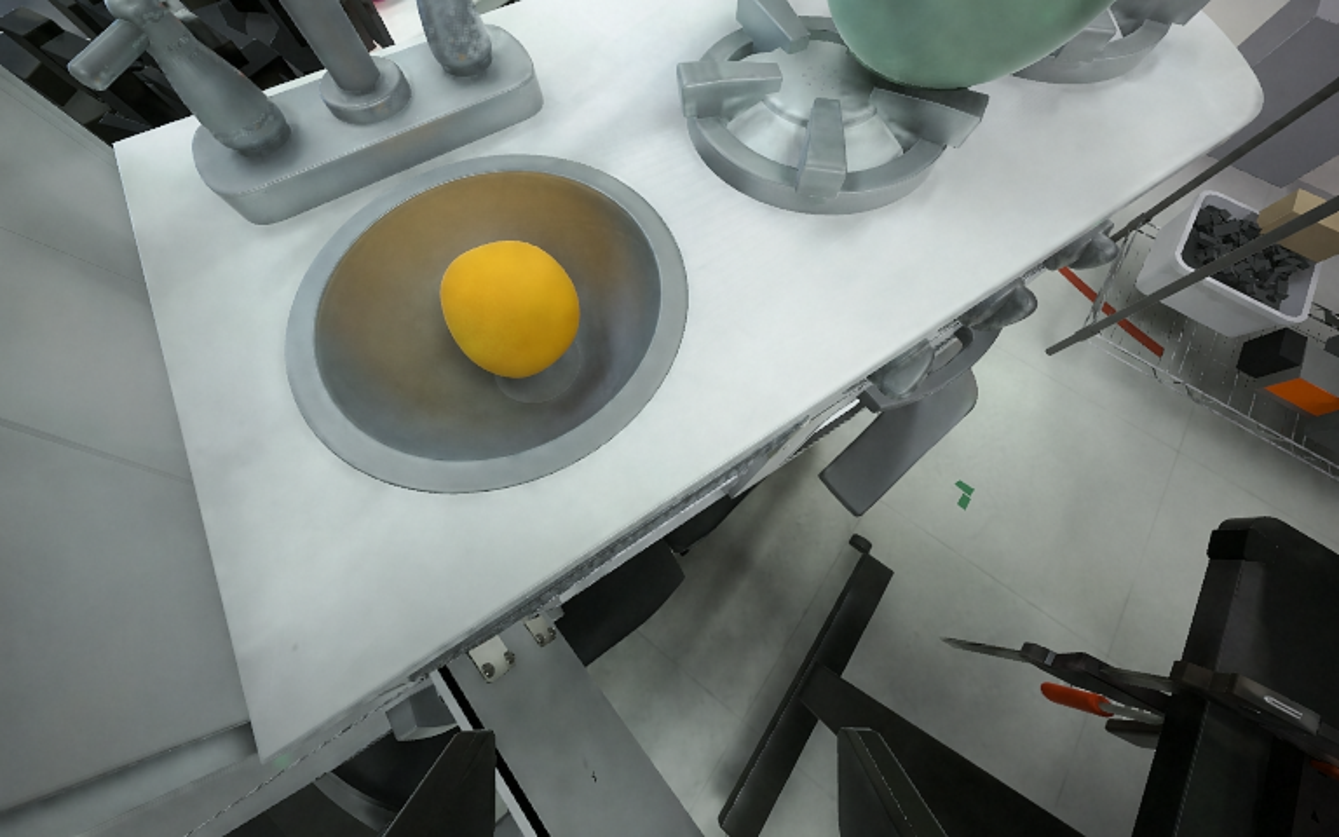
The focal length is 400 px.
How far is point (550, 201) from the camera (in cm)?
20.6
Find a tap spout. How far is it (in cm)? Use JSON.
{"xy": [342, 46], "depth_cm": 16.5}
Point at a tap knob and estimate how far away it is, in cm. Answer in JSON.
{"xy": [173, 44], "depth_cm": 14.3}
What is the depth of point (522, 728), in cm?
22.0
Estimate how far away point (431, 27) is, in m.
0.176
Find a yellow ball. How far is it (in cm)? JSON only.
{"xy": [501, 313], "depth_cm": 17.5}
